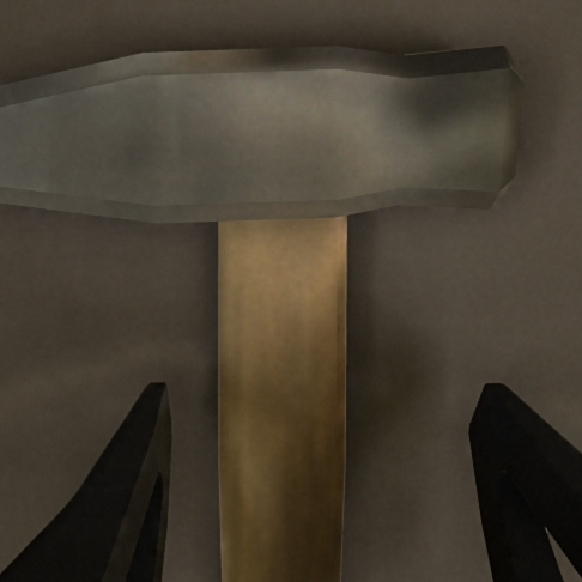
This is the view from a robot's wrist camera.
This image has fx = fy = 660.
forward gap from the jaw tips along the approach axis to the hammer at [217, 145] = 1.2 cm.
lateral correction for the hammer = Left.
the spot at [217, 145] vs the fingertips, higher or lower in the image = Higher.
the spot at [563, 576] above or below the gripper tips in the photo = Below.
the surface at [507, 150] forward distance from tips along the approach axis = 1.1 cm.
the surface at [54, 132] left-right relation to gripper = Left.
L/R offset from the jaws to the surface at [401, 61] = 0.9 cm to the right.
